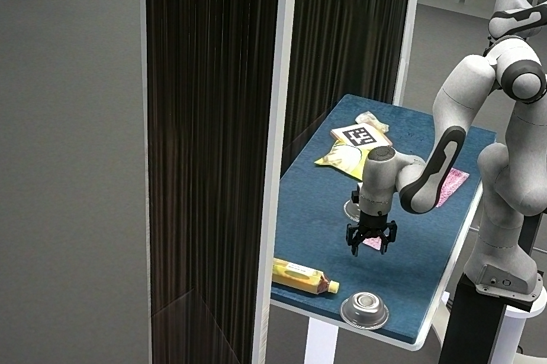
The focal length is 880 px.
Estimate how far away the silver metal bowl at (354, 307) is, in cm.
231.3
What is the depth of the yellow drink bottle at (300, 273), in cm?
237.2
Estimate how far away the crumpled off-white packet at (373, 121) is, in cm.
319.0
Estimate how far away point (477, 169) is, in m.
3.009
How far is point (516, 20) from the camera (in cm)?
270.5
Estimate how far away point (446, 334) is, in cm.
260.8
